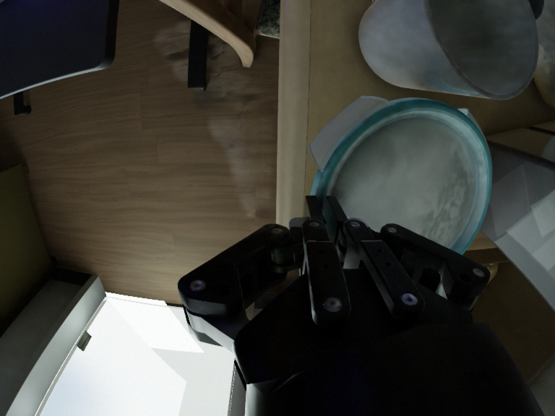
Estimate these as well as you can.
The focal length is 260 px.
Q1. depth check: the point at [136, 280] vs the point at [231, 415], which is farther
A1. the point at [136, 280]

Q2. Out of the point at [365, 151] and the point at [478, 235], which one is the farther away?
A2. the point at [478, 235]

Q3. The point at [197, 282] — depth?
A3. about 0.086 m

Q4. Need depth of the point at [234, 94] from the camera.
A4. about 0.911 m

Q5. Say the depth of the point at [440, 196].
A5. about 0.180 m

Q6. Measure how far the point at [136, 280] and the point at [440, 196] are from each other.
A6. about 1.470 m

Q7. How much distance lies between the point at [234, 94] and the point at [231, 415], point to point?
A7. about 1.132 m

